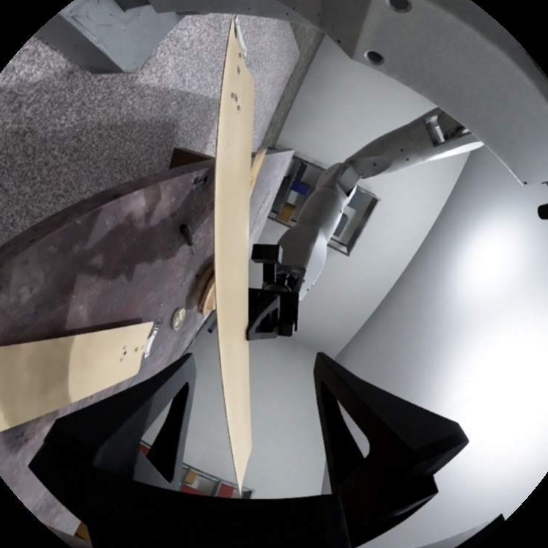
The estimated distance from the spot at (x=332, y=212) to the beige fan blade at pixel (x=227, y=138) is seventeen inches.
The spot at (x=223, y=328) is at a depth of eight inches.
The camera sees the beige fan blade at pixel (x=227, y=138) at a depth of seven inches.
